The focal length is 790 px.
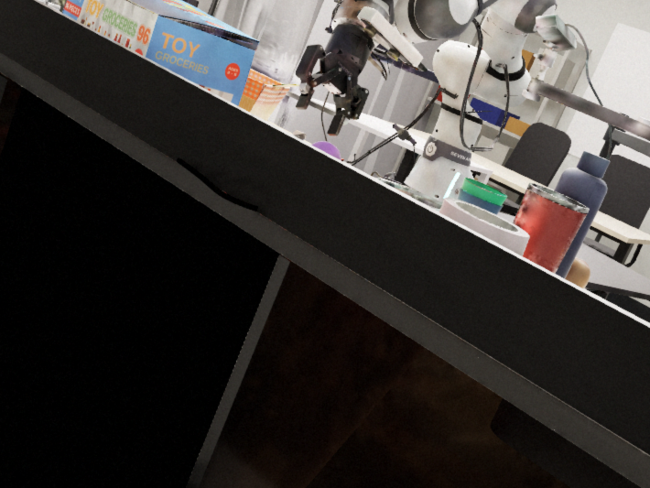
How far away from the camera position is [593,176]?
1.150 m

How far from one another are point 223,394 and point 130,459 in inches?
8.66

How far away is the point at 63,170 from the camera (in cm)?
121.4

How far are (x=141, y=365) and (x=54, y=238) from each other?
10.48 inches

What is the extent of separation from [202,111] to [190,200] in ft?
0.398

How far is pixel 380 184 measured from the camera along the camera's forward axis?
870mm

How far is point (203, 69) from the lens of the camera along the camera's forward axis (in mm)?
1247

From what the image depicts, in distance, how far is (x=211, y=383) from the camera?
103.1cm

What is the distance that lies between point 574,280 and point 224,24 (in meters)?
0.718

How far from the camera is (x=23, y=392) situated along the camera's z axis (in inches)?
49.43

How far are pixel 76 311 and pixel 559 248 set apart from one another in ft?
2.326

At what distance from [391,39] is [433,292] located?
1.831 ft

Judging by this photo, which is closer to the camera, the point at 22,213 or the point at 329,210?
the point at 329,210

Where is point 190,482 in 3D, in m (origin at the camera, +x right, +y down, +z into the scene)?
(-0.170, 0.302, 1.019)

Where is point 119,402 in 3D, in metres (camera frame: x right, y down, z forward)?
(-0.289, 0.223, 1.129)

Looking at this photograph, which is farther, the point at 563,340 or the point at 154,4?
the point at 154,4

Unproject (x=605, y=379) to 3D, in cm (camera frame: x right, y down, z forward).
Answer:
(25.9, 12.5, 72.6)

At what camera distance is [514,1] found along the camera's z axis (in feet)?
5.279

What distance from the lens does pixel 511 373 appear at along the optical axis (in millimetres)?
775

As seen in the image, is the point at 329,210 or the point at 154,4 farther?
the point at 154,4

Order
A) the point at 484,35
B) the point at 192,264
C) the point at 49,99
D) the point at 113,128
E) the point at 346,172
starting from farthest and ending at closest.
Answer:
the point at 484,35, the point at 49,99, the point at 113,128, the point at 192,264, the point at 346,172

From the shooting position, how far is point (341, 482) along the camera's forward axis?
125.2 centimetres

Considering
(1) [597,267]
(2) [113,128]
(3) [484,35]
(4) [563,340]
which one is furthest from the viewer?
(1) [597,267]
